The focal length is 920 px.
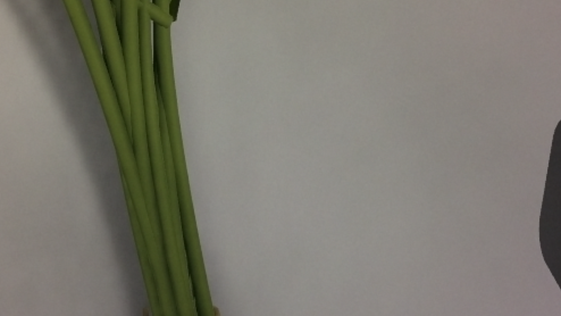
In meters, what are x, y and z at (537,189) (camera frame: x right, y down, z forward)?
(0.089, 0.011, 0.328)

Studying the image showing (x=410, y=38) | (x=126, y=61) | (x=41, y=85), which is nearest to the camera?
(x=126, y=61)

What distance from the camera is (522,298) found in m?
0.327

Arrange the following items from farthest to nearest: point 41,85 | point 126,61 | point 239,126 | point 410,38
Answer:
point 410,38 > point 239,126 > point 41,85 > point 126,61

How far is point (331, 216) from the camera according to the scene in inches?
11.75

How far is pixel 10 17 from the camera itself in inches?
10.17

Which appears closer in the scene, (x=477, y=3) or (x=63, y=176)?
(x=63, y=176)

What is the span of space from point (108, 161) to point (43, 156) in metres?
0.019

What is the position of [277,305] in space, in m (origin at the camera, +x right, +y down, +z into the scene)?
(-0.001, 0.046, 0.293)

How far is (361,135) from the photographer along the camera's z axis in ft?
0.989

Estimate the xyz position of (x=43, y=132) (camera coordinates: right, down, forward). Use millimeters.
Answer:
(-68, -7, 263)

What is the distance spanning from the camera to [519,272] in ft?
1.070

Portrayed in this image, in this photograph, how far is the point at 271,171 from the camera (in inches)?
11.43

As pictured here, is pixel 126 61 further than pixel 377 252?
No

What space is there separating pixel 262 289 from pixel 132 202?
6.4 centimetres

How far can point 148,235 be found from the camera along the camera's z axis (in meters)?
0.247

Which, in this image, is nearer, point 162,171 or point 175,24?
point 162,171

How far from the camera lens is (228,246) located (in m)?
0.286

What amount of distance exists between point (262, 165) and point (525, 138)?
9.7 centimetres

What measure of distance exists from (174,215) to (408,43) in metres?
0.106

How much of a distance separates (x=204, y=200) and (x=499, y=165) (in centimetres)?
10.6

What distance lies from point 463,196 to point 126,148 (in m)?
0.129

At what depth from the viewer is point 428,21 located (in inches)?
12.16
